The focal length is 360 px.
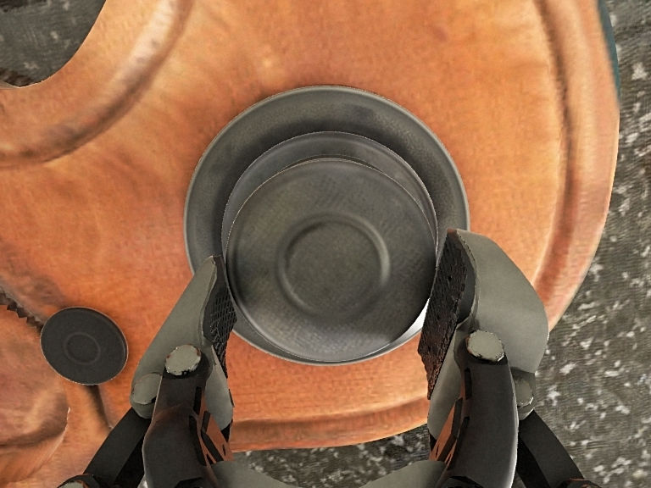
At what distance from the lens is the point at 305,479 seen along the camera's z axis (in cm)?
27.3

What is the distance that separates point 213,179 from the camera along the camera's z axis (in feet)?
0.53

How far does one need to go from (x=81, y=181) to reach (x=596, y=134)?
236 millimetres

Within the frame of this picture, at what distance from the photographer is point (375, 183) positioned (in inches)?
4.70

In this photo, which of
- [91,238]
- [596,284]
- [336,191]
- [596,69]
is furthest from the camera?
[596,284]

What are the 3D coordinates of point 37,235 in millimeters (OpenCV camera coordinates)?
(-140, -4, 175)

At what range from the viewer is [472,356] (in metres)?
0.08

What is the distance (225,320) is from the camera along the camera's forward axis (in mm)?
117

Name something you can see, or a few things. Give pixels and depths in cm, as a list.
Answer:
- large burner ring (259, 130): 15.7 cm

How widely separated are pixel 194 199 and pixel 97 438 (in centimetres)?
15.4

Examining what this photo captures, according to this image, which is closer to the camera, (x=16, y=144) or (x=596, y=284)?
(x=16, y=144)

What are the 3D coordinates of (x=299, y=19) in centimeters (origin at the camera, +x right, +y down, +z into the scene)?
(-1.1, -9.4, 15.0)

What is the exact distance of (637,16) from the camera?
19.3 centimetres

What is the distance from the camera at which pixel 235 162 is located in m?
0.16

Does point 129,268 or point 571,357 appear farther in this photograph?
point 571,357

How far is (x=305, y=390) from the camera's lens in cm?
19.4

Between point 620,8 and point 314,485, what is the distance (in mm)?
363

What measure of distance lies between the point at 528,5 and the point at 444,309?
0.439ft
